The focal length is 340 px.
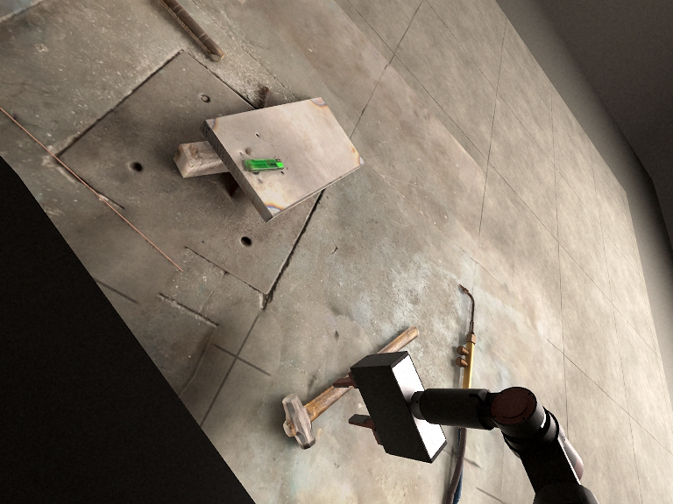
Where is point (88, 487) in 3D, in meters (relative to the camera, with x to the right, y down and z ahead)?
(-0.139, 0.133, 0.191)

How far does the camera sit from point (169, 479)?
0.701 ft

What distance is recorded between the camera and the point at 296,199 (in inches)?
26.20

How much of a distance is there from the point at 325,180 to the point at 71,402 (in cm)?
61.9

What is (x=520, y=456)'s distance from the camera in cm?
35.2

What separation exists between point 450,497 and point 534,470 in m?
0.528

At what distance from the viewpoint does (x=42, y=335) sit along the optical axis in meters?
0.198

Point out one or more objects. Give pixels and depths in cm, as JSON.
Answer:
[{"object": "grey metal slab", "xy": [290, 130], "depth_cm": 73.1}, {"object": "hammer", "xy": [291, 403], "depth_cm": 57.6}, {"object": "brass gas torch", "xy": [466, 351], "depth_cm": 91.5}, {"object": "green lighter", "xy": [251, 166], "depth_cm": 60.1}, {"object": "small support block", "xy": [192, 162], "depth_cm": 57.7}]

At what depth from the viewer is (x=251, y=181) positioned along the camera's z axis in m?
0.602

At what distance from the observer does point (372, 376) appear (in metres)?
0.487

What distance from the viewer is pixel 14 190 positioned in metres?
0.210

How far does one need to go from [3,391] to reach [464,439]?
2.837ft

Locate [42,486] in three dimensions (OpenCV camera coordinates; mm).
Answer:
(-156, 125, 181)

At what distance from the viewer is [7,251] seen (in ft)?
0.657

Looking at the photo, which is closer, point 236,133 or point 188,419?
point 188,419

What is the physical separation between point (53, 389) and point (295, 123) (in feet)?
2.197

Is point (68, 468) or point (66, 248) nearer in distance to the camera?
point (68, 468)

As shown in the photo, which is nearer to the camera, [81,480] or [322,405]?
[81,480]
